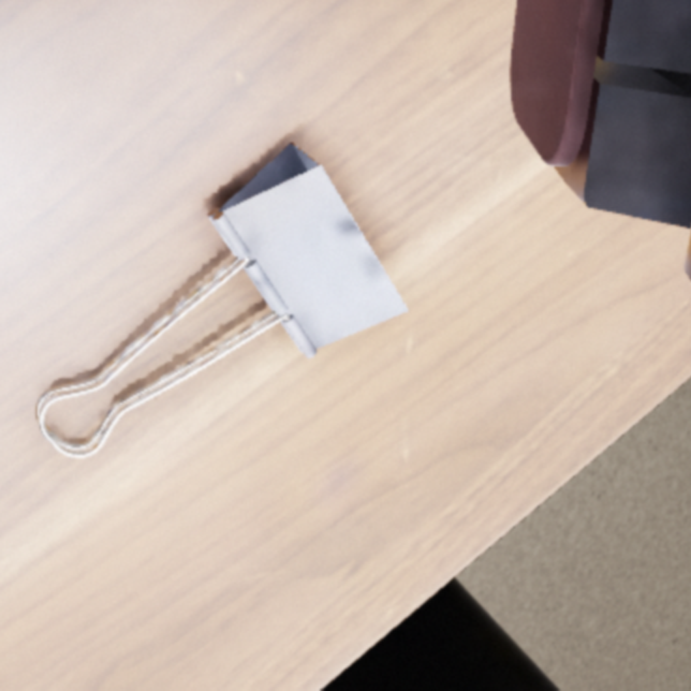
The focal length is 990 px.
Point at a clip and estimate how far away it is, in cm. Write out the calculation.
Position in the image: (296, 218)
Edge pixels: (35, 414), (355, 223)
Size in the image = √((355 − 35)² + (414 − 223)²) = 373 px
Actual size ≈ 9.7 cm
Distance = focal length × actual size / size in the image = 990 × 9.7 / 373 = 25.7 cm
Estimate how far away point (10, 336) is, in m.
0.26
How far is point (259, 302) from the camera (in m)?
0.28
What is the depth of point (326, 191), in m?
0.25
